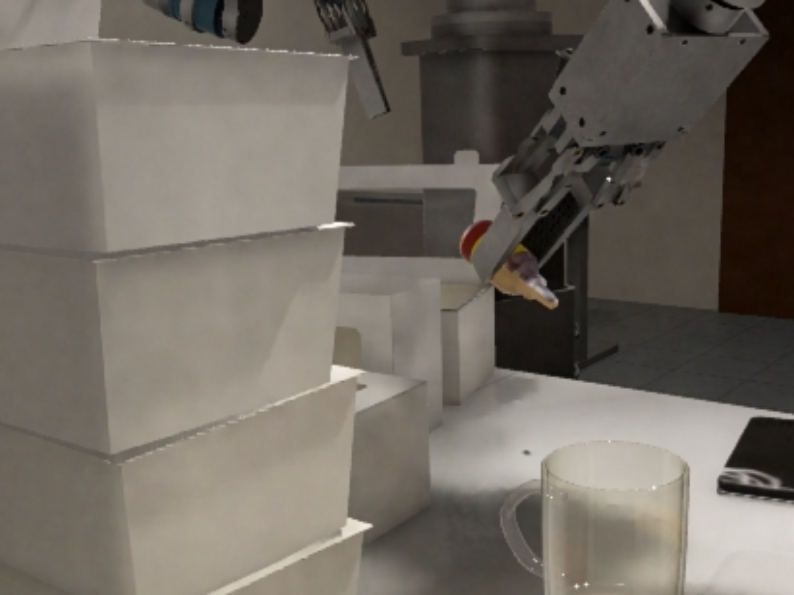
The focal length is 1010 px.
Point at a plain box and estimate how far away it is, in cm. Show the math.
Pixel: (114, 172)
Edges: (93, 251), (107, 39)
Span in pixels = sqrt((107 - 93)**2 + (251 - 39)**2) = 212 px
Real span ~ 7.1 cm
Distance from the camera = focal length * real span / span in pixels = 1010 * 7.1 / 212 = 33.8 cm
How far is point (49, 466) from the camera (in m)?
0.400
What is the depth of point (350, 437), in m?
0.468
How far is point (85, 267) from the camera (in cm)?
35.4
